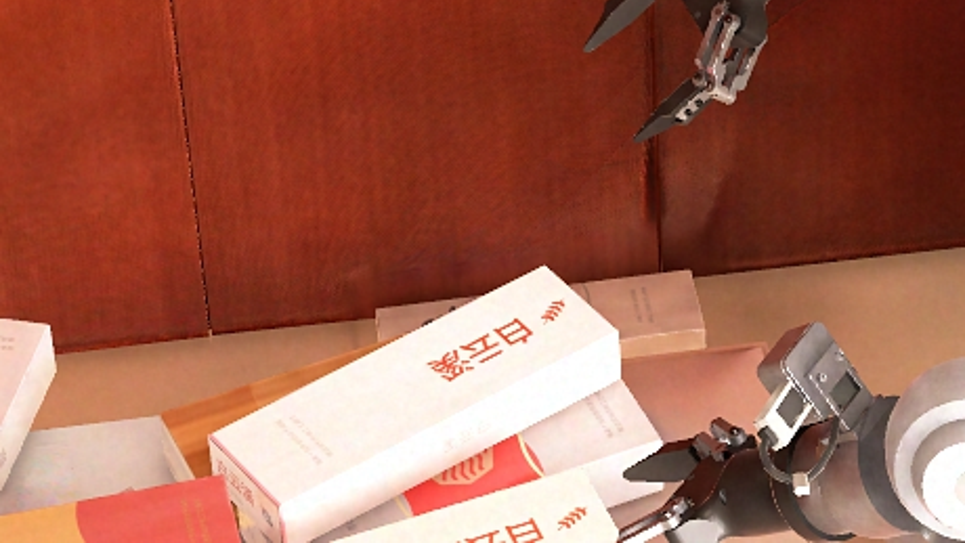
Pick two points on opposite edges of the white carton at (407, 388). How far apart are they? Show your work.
Actual size ≈ 10.0 cm
Edges: (386, 345), (448, 469)
Size in pixels = √((448 − 386)² + (469 − 345)²) = 139 px
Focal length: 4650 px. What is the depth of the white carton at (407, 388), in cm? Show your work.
Distance from the camera = focal length × actual size ÷ size in pixels = 4650 × 10.0 ÷ 139 = 334.5 cm
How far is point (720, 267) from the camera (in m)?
4.085
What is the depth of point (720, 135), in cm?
398.8
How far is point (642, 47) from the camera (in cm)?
390.2
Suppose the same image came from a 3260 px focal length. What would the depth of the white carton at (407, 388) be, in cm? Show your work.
Distance from the camera = focal length × actual size ÷ size in pixels = 3260 × 10.0 ÷ 139 = 234.5 cm
